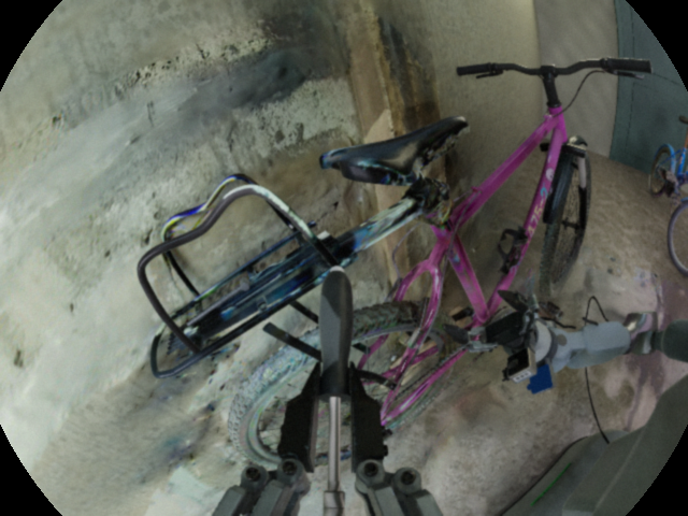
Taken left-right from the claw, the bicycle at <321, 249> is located 17 mm left.
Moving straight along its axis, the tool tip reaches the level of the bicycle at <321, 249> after 142 mm.
